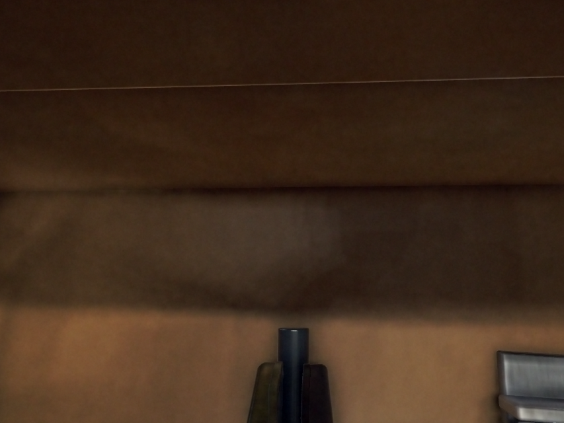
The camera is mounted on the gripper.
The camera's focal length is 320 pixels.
Compute the depth of the spot at (x=496, y=298) in camera coordinates. (Unit: millimeters)
~101 millimeters
Find the depth of the spot at (x=184, y=225). (Unit: millimeters)
~118 millimeters
Can you tell how far the spot at (x=143, y=364) is from the camera, in millimeters?
~108 millimeters
Given 50 millimeters, is the spot at (x=428, y=243) nearer the camera than that? Reply YES or NO.
NO
How far from the camera would you say the spot at (x=94, y=383) is, in millimeters?
~108 millimeters
